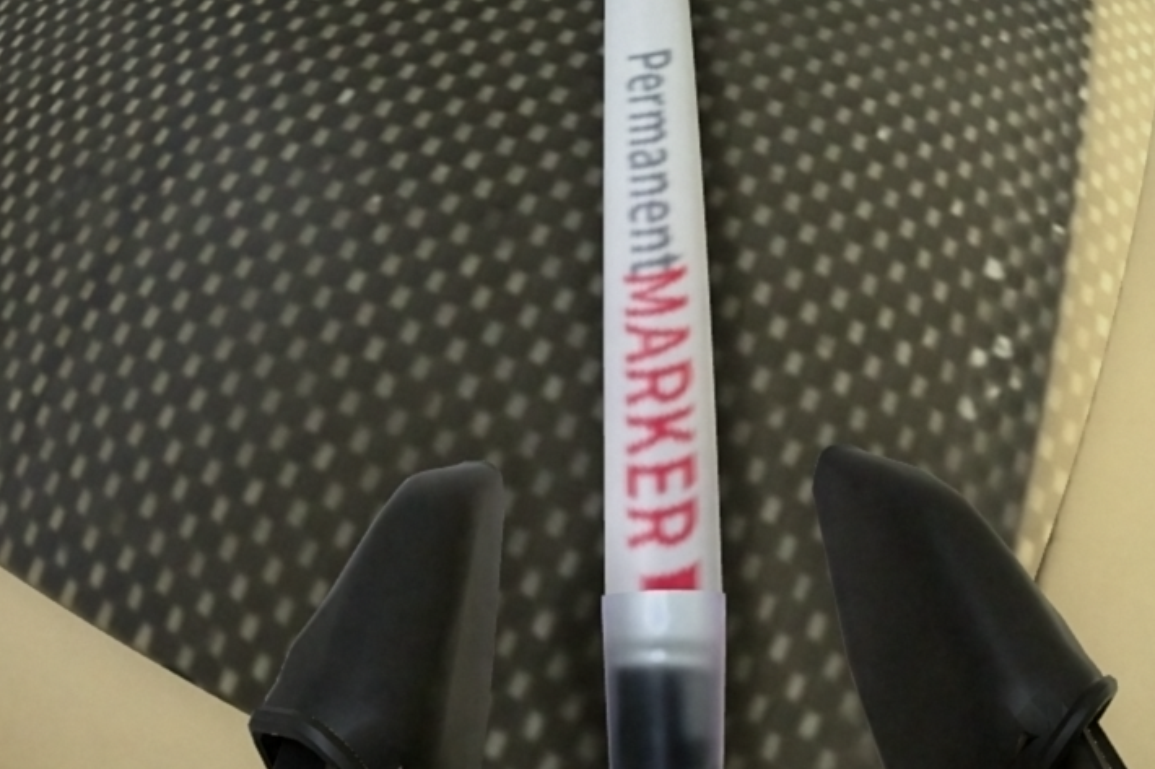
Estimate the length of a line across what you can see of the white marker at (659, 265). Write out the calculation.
Real size ≈ 1.5 cm
Endpoints: (603, 265), (707, 265)
Size in the image = 707 − 603 = 104 px
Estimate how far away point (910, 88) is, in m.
0.141
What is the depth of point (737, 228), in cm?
13.1
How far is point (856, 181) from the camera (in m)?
0.135
